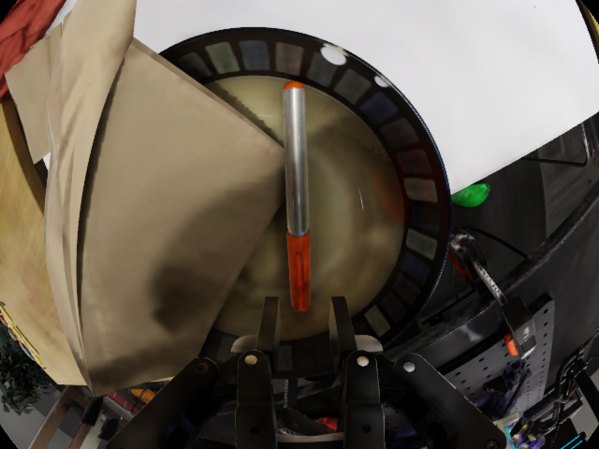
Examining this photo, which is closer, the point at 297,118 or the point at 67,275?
the point at 67,275

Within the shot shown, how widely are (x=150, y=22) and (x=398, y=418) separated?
0.486m

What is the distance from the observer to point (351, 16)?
0.146m

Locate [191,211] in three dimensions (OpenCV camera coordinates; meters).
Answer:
(-0.043, -0.005, 0.093)

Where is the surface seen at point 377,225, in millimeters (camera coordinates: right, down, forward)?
(45, 1, 139)

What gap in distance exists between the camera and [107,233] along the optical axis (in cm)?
6.9

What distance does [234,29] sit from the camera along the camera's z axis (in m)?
0.071

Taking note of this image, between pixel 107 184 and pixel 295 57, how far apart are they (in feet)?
0.276

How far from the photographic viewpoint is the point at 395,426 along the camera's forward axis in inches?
8.45

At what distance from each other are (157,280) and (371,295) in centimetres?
12.0

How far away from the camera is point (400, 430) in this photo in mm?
223

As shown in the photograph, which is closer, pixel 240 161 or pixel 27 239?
pixel 240 161

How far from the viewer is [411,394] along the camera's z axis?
8.5 centimetres

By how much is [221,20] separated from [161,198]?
0.179 metres

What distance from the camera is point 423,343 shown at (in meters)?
0.170

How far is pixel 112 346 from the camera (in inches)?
3.37

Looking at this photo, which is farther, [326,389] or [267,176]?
[326,389]
